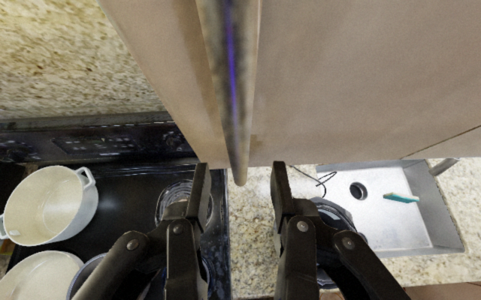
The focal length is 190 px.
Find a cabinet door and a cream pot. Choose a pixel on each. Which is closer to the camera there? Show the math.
Cabinet door: pixel (473, 142), depth ≈ 19.7 cm
Cream pot: pixel (62, 205), depth ≈ 71.9 cm
Comparison: 19.7 < 71.9
Closer: cabinet door
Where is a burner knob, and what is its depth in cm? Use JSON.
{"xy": [12, 154], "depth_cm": 55.9}
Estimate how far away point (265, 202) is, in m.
0.790
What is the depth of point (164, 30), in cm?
6.9
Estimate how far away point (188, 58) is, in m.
0.080
